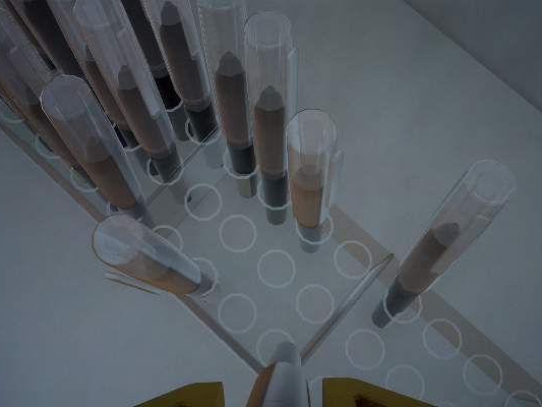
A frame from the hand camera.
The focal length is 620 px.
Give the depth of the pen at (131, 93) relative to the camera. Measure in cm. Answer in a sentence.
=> Looking through the camera, the pen at (131, 93) is about 16 centimeters away.
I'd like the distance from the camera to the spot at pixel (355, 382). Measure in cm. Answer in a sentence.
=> In this image, the depth of the spot at pixel (355, 382) is roughly 9 centimeters.
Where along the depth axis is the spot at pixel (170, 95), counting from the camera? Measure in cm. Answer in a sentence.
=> The distance from the camera to the spot at pixel (170, 95) is 22 centimeters.
